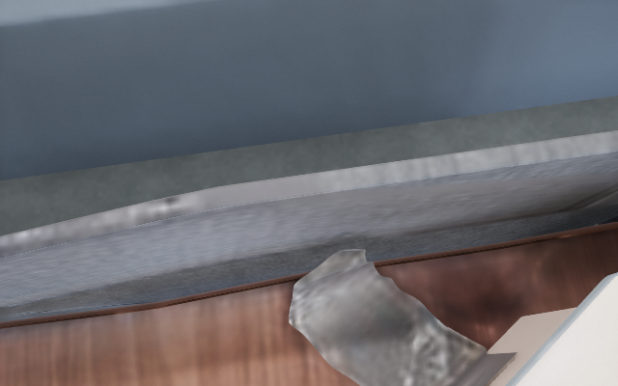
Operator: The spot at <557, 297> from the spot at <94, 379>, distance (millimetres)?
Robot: 233 millimetres
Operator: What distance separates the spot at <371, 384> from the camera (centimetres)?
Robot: 30.1 centimetres
